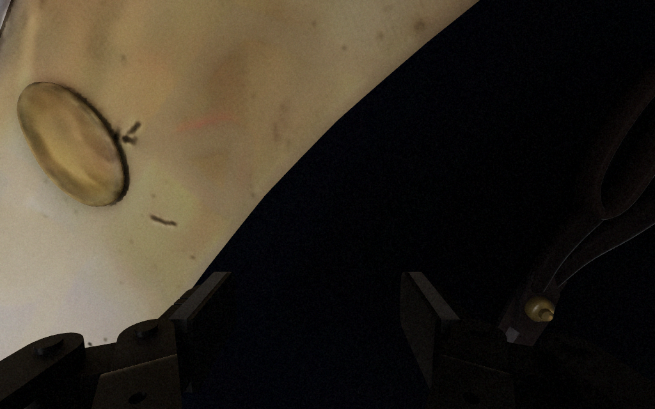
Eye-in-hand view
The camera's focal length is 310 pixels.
Please tell me the depth of the brown scissors seen at <547, 273> as seen from the camera.
(A) 3.3 inches
(B) 0.7 inches
(C) 7.2 inches
(D) 1.5 inches
C
Give an estimate of the distance between the brown scissors seen at <547, 273> and the yellowish-brown oval block seen at <99, 176>.
(A) 10.6 inches
(B) 6.2 inches
A
Which is nearest the camera out of the spot at <170, 317> and the yellowish-brown oval block seen at <99, 176>?
(A) the spot at <170, 317>
(B) the yellowish-brown oval block seen at <99, 176>
A
